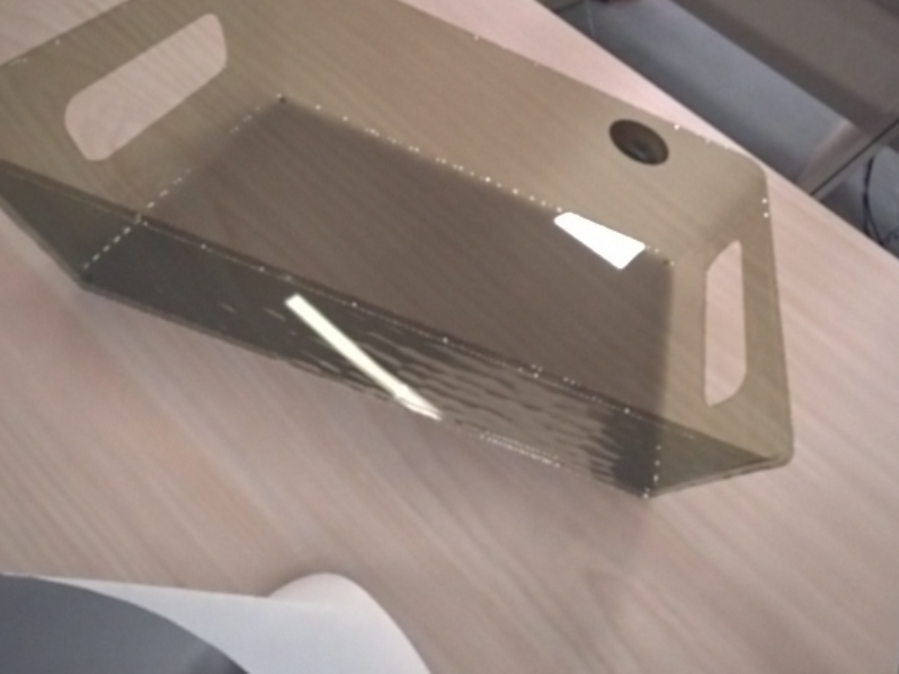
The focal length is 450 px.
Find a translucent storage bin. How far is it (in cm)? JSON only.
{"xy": [413, 169], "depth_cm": 25.3}
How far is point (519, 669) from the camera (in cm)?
15.3
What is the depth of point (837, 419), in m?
0.25
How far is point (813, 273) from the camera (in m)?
0.31
